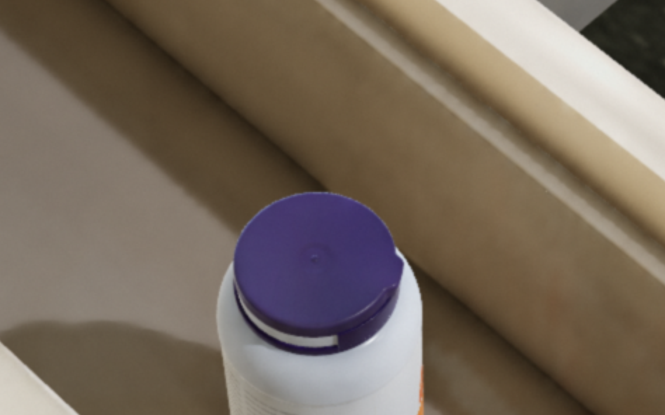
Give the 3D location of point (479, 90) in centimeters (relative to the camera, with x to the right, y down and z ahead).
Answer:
(3.7, -3.0, 77.0)

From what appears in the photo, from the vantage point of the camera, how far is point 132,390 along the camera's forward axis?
82.5cm

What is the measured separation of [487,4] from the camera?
0.76 meters

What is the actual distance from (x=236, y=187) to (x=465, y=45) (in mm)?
121

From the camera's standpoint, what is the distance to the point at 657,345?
0.76 metres

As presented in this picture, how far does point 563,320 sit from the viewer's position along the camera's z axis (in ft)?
2.60

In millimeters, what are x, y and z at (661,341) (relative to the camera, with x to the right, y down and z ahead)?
(82, 33, 756)

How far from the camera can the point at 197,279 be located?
844mm

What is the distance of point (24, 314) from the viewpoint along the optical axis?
839mm

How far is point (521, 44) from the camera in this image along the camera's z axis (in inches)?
29.52

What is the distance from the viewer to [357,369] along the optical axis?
2.378ft

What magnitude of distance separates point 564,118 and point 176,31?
0.538 feet

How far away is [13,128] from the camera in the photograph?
2.865ft

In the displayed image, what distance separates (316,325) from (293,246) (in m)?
0.02

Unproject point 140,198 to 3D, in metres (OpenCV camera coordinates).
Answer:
(-0.054, -0.003, 0.859)
